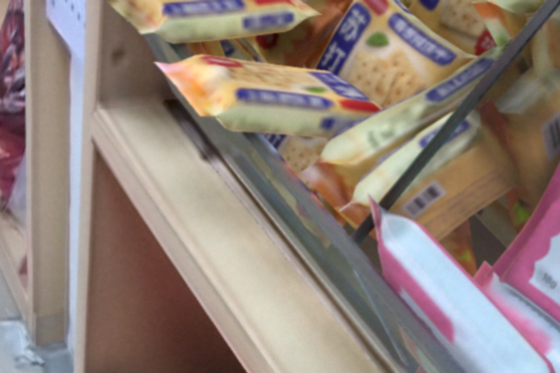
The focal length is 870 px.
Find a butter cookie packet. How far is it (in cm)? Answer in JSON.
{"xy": [493, 362], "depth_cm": 21.2}
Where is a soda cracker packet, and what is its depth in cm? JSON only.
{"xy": [315, 101], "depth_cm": 29.8}
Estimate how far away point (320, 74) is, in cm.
31.7
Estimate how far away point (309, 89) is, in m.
0.301
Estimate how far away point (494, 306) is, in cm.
22.1
